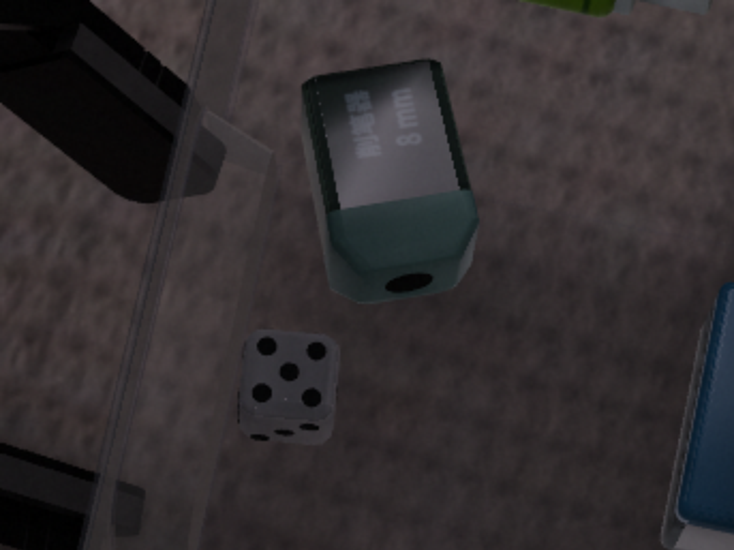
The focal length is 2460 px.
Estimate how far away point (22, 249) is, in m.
0.484
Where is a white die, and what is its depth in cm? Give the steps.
Location: (283, 369)
Edges: (283, 442), (293, 332)
Size in the image = √((293 - 283)² + (442 - 332)²) = 110 px
Actual size ≈ 1.9 cm
Depth = focal length × actual size / size in the image = 2460 × 1.9 / 110 = 42.5 cm
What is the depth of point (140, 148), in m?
0.393
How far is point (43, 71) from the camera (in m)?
0.378
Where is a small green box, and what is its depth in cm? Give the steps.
Location: (409, 103)
Edges: (308, 167), (458, 137)
Size in the image = √((458 - 308)² + (167 - 137)²) = 153 px
Actual size ≈ 2.5 cm
Depth = focal length × actual size / size in the image = 2460 × 2.5 / 153 = 40.2 cm
